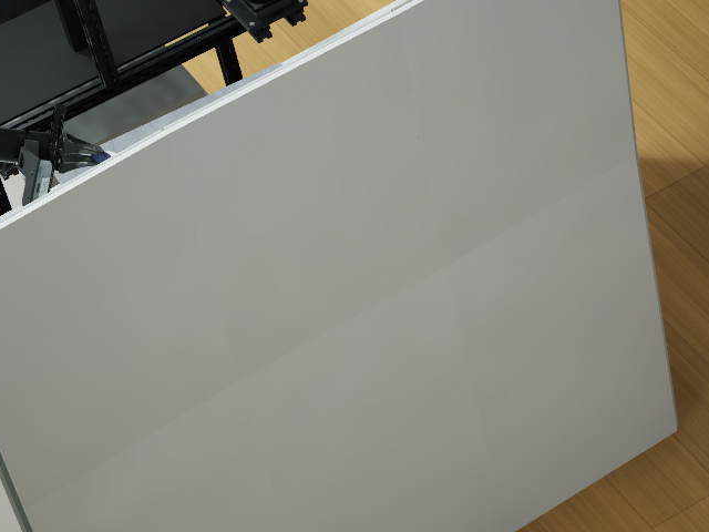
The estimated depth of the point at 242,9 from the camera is 16 feet.
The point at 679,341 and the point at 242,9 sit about 4 feet from each other.
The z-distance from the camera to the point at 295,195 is 14 feet.
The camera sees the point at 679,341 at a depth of 17 feet.
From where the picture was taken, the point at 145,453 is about 14 feet away.
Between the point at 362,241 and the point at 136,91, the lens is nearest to the point at 362,241.
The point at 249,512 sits 15 feet from the camera.
